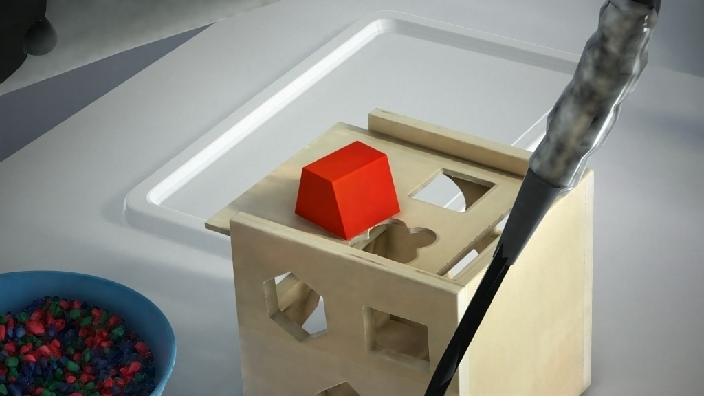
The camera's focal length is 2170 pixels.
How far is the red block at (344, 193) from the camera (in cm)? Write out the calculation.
Physical size ≈ 5.4 cm
Opposite edges: (299, 216), (390, 171)
Size in the image = √((390 - 299)² + (216 - 171)²) = 102 px
Depth = focal length · physical size / size in the image = 2170 · 5.4 / 102 = 114.9 cm
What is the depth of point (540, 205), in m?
0.534
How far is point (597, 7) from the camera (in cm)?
164.4
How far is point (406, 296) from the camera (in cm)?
108.0
